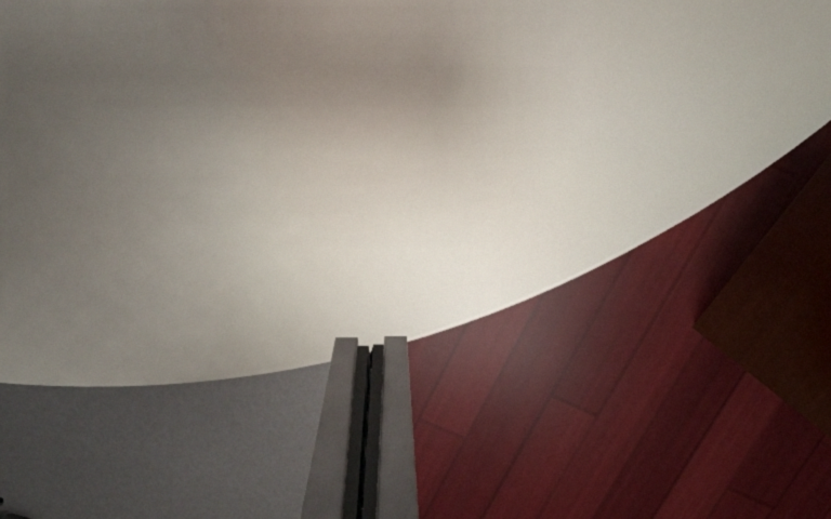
### Left of the end effector or right of it, where's the surface at (733, 181)?
(A) left
(B) right
B

### How much more must the gripper move forward for its fingers to be level with the surface at (733, 181)?
(A) 32.1cm
(B) 22.0cm
(C) 15.1cm
(D) 10.4cm
D

### How far apart are the fingertips and the surface at (39, 8)?
(A) 17.7cm
(B) 11.3cm
(C) 7.2cm
(D) 4.6cm
A

### The surface at (69, 29) on the left side of the tool?
(A) No
(B) Yes
B

